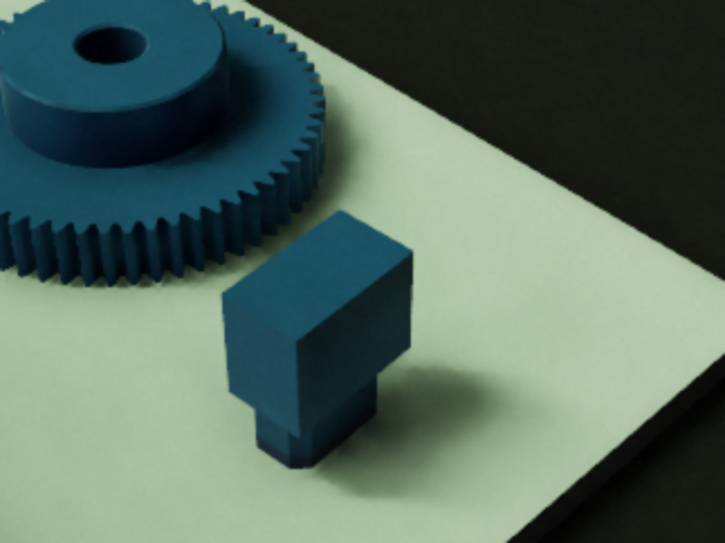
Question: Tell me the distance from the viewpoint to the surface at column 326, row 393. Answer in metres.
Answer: Seen from the camera, the surface at column 326, row 393 lies at a depth of 0.18 m.

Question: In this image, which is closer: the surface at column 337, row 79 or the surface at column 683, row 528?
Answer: Between the surface at column 683, row 528 and the surface at column 337, row 79, the nearer to the camera turns out to be the surface at column 683, row 528.

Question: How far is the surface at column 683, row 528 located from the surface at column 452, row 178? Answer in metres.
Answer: The surface at column 683, row 528 and the surface at column 452, row 178 are 0.07 m apart.

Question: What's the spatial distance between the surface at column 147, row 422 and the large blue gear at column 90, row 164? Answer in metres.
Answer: Taking depth into account, the surface at column 147, row 422 and the large blue gear at column 90, row 164 are 0.04 m apart.

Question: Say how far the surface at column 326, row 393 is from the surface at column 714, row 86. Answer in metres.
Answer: Measured in 3D, the distance from the surface at column 326, row 393 to the surface at column 714, row 86 is 0.12 m.

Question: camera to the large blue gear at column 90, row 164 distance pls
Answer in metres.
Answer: The depth of the large blue gear at column 90, row 164 is 0.22 m.

